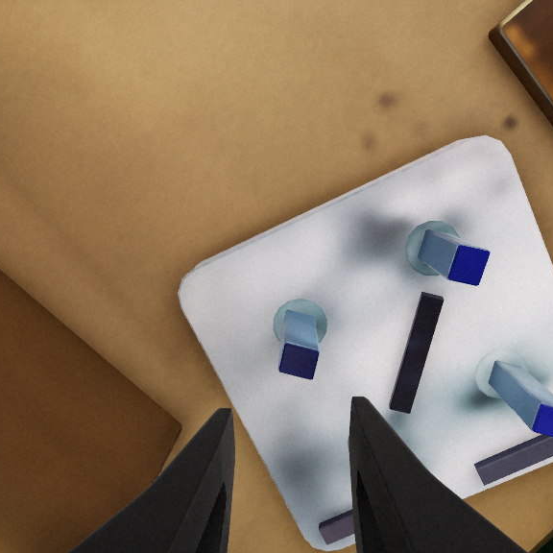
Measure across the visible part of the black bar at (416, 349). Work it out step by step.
Real span ~ 5.1 cm
Edges: (398, 411), (433, 294)
Span in the image = sqrt((433 - 398)**2 + (411 - 294)**2) = 122 px
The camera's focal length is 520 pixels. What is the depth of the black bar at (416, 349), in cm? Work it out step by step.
Distance from the camera = focal length * real span / span in the image = 520 * 5.1 / 122 = 21.7 cm
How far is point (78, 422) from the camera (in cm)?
20.0
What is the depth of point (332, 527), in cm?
22.9
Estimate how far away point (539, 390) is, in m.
0.19
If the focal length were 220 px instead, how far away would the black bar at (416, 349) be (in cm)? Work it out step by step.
Distance from the camera = focal length * real span / span in the image = 220 * 5.1 / 122 = 9.2 cm
